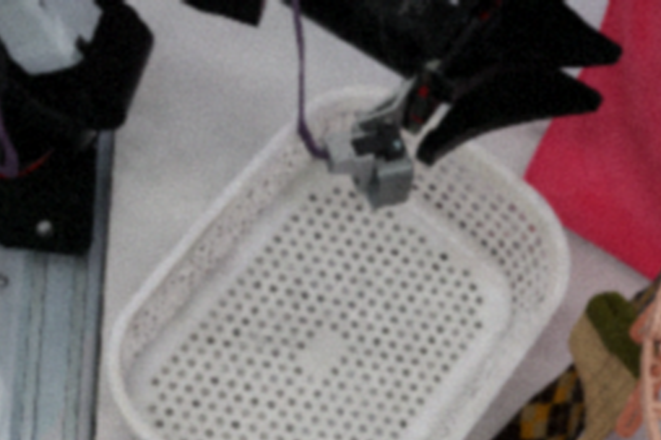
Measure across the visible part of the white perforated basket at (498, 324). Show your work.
True size ≈ 24.5 cm
Edge pixels: (205, 213), (473, 428)
Size in pixels = sqrt((473 - 205)^2 + (428 - 213)^2) = 344 px
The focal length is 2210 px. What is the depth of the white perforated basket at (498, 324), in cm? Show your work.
Distance = focal length * true size / size in pixels = 2210 * 24.5 / 344 = 157.4 cm
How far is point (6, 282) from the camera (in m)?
1.597
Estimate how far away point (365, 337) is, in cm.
167.9
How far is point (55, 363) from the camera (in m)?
1.594
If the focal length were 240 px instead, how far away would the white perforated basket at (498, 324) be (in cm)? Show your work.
Distance = focal length * true size / size in pixels = 240 * 24.5 / 344 = 17.1 cm
